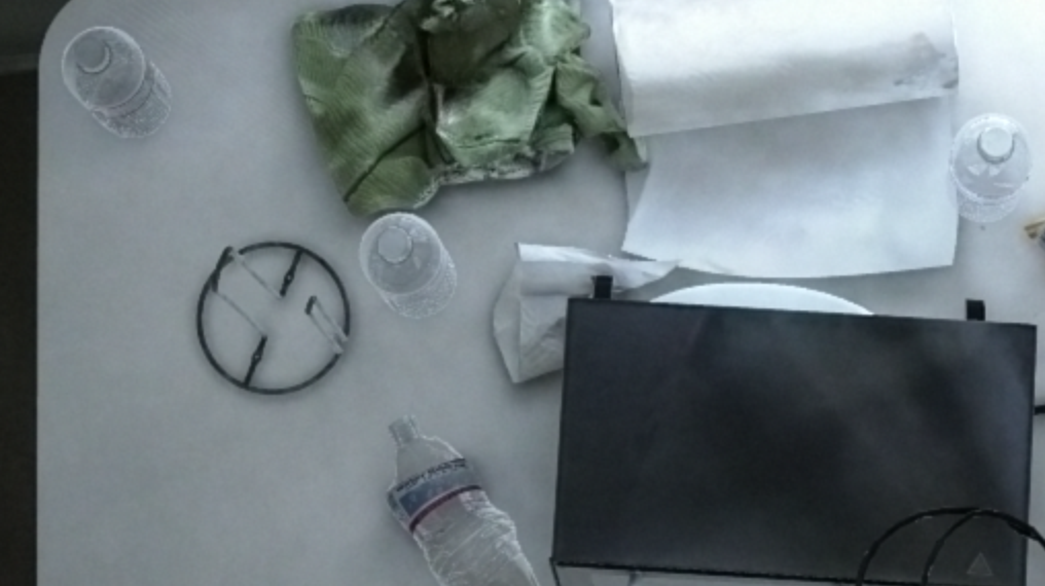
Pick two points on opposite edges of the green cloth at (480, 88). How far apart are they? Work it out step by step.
Real size: about 22.6 cm
Edge pixels: (317, 138), (583, 58)
Size in the image = sqrt((583 - 317)^2 + (138 - 58)^2) = 278 px
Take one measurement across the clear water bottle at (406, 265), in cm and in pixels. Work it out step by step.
Real size: about 6.3 cm
Edge pixels: (374, 287), (442, 242)
Size in the image = sqrt((442 - 374)^2 + (287 - 242)^2) = 82 px
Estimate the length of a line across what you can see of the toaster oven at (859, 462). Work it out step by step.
Real size: about 35.6 cm
Edge pixels: (557, 444), (1030, 473)
Size in the image = sqrt((1030 - 557)^2 + (473 - 444)^2) = 474 px
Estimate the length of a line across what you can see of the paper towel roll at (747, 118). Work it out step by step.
Real size: about 27.5 cm
Edge pixels: (625, 125), (948, 108)
Size in the image = sqrt((948 - 625)^2 + (125 - 108)^2) = 323 px
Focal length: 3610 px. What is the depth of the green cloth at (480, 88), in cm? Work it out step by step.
Distance from the camera = focal length * real size / size in the image = 3610 * 22.6 / 278 = 293.5 cm
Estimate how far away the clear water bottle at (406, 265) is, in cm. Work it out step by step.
Distance from the camera = focal length * real size / size in the image = 3610 * 6.3 / 82 = 277.4 cm
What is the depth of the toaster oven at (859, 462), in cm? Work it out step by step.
Distance from the camera = focal length * real size / size in the image = 3610 * 35.6 / 474 = 271.1 cm
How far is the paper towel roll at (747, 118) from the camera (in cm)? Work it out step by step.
Distance from the camera = focal length * real size / size in the image = 3610 * 27.5 / 323 = 307.4 cm
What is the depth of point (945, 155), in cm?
295.4
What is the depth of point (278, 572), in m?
2.92
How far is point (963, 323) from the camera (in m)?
2.73
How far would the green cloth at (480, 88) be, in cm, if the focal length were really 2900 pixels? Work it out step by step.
Distance from the camera = focal length * real size / size in the image = 2900 * 22.6 / 278 = 235.8 cm
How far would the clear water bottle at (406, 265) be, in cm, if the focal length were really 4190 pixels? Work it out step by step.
Distance from the camera = focal length * real size / size in the image = 4190 * 6.3 / 82 = 321.9 cm
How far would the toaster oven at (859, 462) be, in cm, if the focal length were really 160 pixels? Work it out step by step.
Distance from the camera = focal length * real size / size in the image = 160 * 35.6 / 474 = 12.0 cm
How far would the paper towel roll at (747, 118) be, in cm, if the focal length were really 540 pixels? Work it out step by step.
Distance from the camera = focal length * real size / size in the image = 540 * 27.5 / 323 = 46.0 cm
